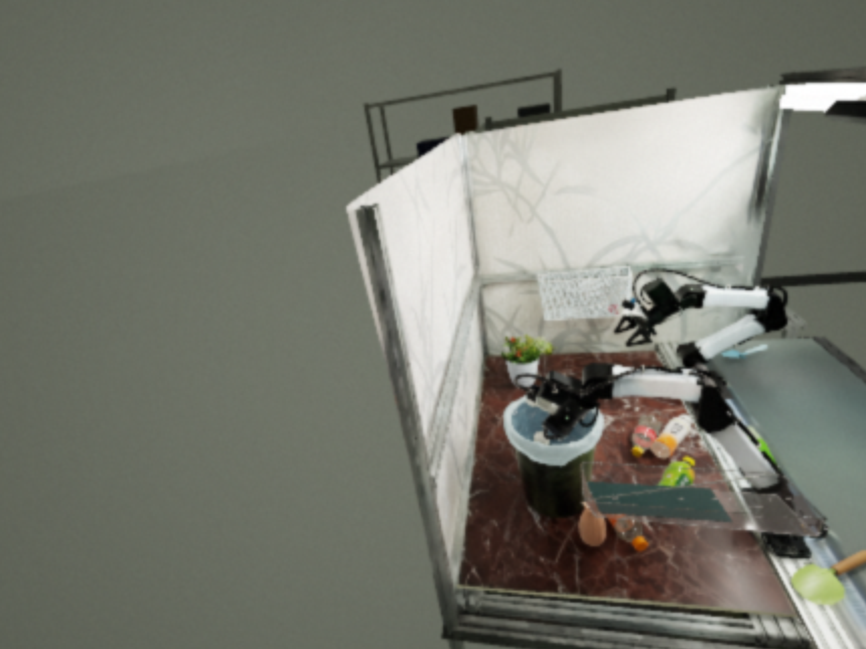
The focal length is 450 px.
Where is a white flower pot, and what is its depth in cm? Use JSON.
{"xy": [526, 361], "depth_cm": 175.8}
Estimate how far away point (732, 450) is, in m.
1.042
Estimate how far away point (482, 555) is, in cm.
116.9
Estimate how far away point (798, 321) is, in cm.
192.8
